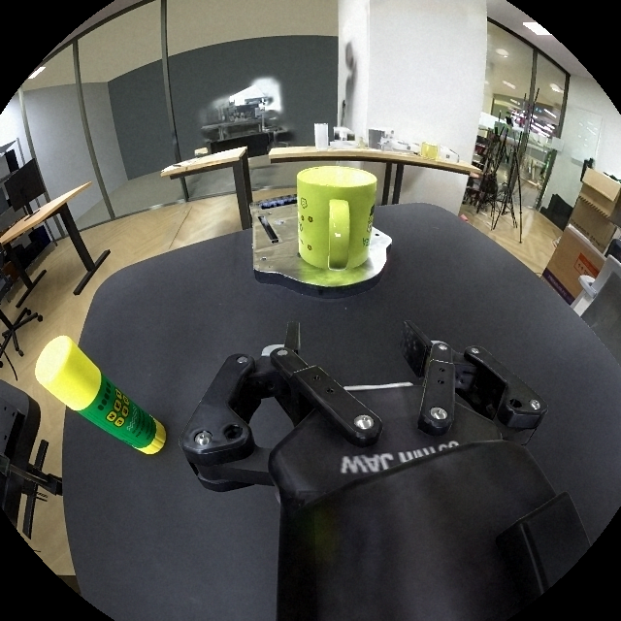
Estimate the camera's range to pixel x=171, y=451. Around 6.0 inches
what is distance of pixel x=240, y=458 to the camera Around 2.7 inches
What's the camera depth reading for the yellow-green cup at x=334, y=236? Around 8.2 inches
